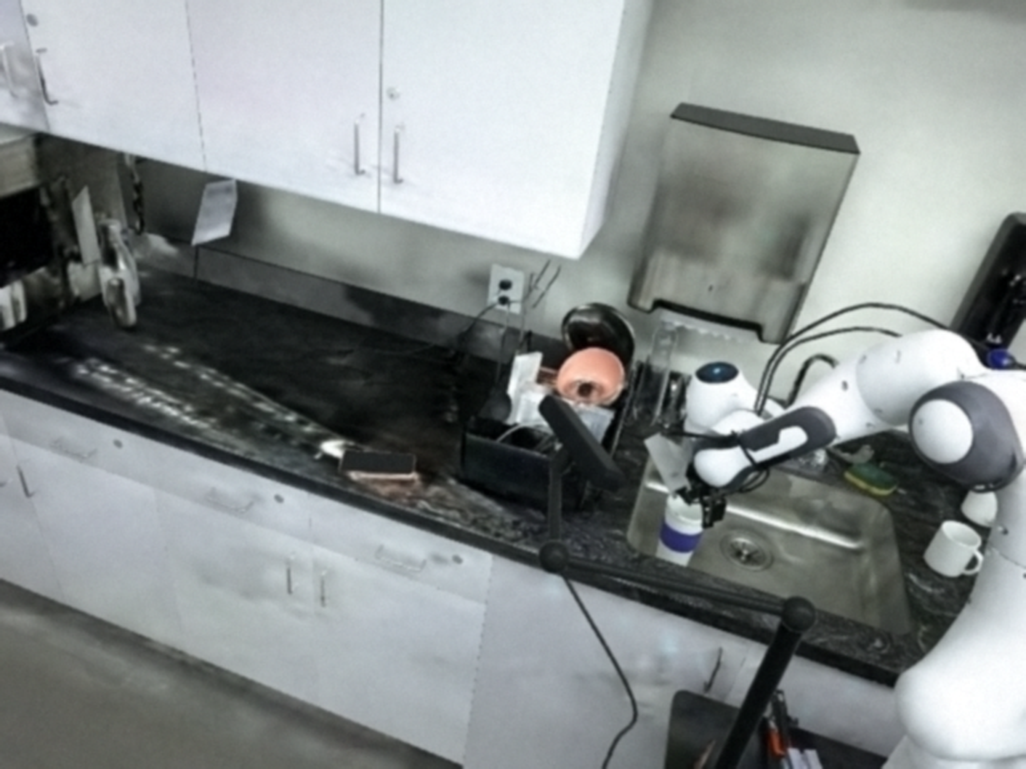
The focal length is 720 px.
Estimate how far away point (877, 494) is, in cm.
158.1
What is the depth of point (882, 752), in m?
1.300
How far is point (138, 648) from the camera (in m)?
2.006
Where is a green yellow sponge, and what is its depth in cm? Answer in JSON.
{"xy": [874, 479], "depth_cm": 159.0}
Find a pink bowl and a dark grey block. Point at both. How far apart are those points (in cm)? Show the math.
Pink bowl: pixel (582, 361), depth ≈ 155.9 cm
Dark grey block: pixel (372, 460), depth ≈ 145.7 cm
Gap in the image plane ≈ 48.3 cm
Depth gap = 155.9 - 145.7 = 10.2 cm
Distance = √(gap in the image plane² + depth gap²) = √(48.3² + 10.2²) = 49.4 cm
